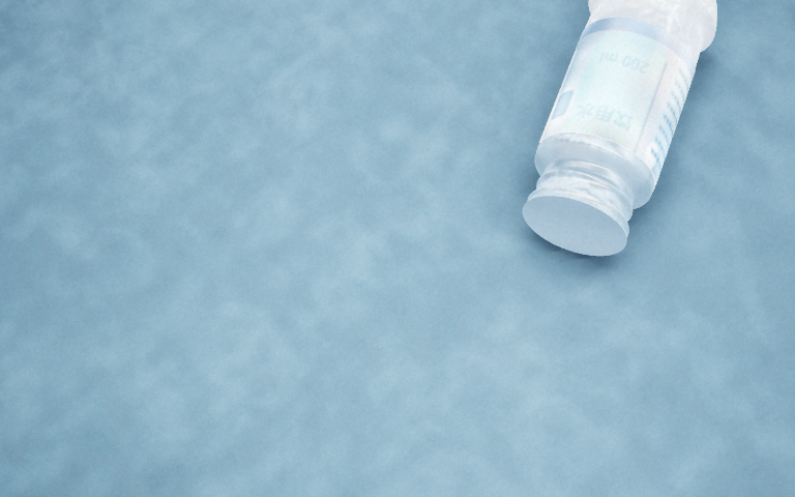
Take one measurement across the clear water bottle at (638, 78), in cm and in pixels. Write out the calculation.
Actual size: about 5.0 cm
Endpoints: (573, 55), (687, 96)
Apparent size = sqrt((687 - 573)^2 + (96 - 55)^2) = 121 px
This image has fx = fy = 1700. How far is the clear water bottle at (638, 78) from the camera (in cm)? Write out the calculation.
Distance from the camera = focal length * actual size / apparent size = 1700 * 5.0 / 121 = 70.2 cm
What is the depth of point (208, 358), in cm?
71.0
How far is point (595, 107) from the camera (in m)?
0.69
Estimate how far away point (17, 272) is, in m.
0.74
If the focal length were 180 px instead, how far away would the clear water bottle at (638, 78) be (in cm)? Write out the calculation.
Distance from the camera = focal length * actual size / apparent size = 180 * 5.0 / 121 = 7.4 cm
